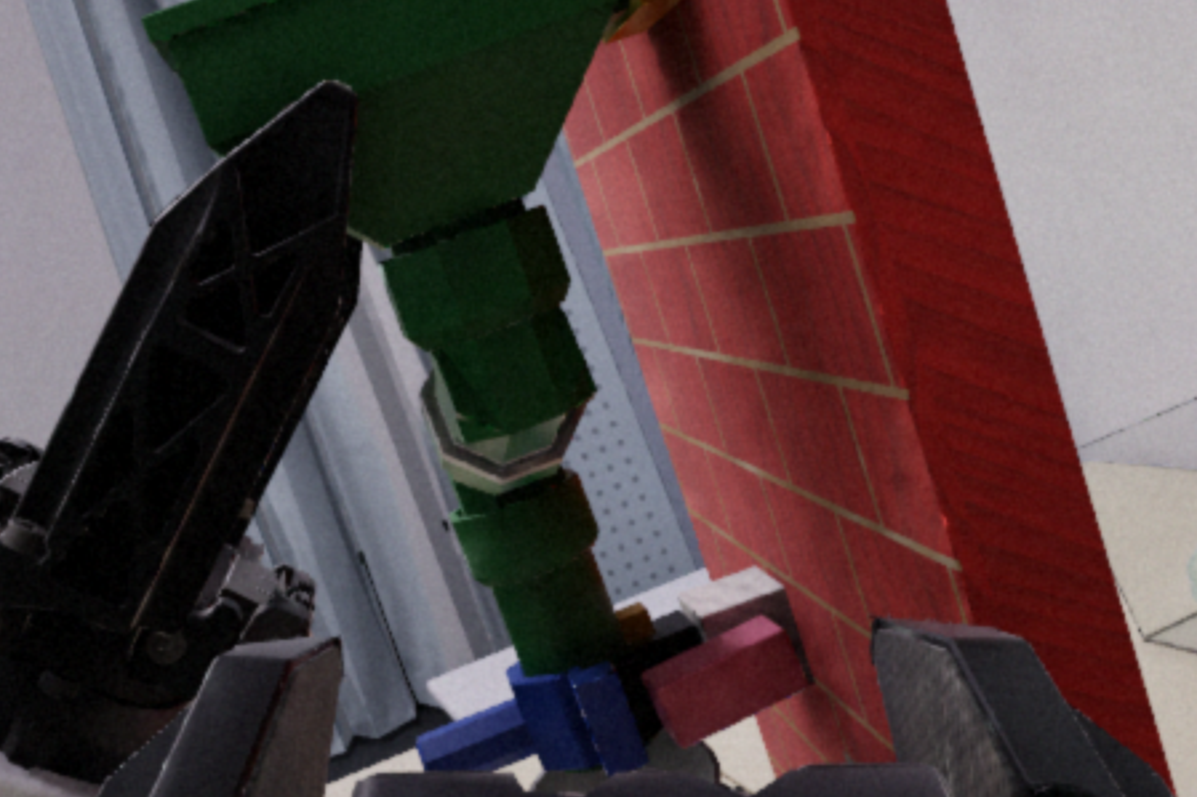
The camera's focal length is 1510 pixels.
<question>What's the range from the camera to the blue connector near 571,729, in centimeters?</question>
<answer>31.1 centimeters.</answer>
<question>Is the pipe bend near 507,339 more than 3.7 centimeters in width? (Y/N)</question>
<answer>N.</answer>
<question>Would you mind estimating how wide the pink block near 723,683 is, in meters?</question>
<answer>0.018 meters.</answer>
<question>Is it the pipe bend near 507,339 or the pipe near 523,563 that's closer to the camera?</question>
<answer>The pipe bend.</answer>
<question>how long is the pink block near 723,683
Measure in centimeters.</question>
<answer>3.0 centimeters.</answer>
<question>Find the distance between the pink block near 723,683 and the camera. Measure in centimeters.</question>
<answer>30.0 centimeters.</answer>
